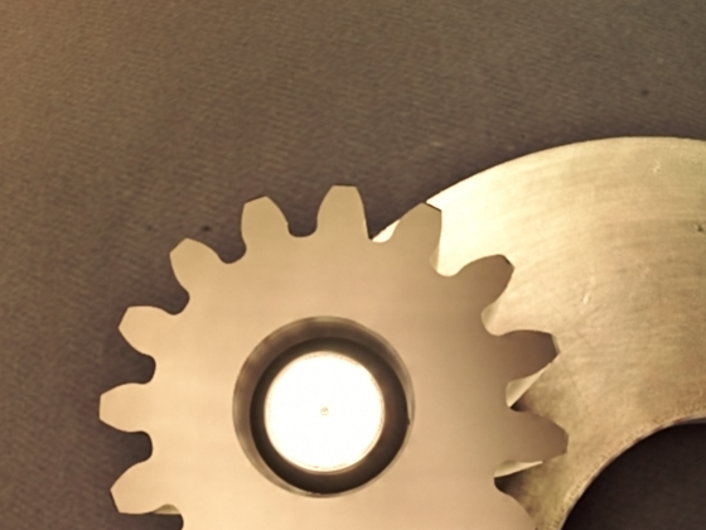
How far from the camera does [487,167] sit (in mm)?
100

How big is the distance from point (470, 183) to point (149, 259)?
0.167 feet

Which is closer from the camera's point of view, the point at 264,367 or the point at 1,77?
the point at 264,367

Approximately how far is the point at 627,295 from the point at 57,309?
3.41 inches

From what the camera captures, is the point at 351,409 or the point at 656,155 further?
the point at 656,155

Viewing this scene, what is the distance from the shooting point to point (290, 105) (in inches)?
4.22

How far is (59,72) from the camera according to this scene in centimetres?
11.6

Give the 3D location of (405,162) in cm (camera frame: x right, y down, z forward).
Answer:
(0.8, -1.6, 10.1)

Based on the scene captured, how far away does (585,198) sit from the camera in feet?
0.288

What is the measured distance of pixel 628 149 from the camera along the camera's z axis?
9.0 cm

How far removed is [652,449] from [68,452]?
8.6 cm

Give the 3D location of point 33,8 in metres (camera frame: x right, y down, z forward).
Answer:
(-0.072, -0.057, 0.125)

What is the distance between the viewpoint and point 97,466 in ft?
0.288

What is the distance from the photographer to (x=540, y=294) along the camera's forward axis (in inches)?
3.27

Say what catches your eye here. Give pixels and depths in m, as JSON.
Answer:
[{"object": "gear", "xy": [266, 321], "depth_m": 0.057}]

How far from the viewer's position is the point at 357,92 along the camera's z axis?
107 millimetres

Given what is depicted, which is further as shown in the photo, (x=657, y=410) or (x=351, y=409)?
(x=657, y=410)

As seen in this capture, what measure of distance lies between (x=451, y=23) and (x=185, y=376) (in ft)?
0.276
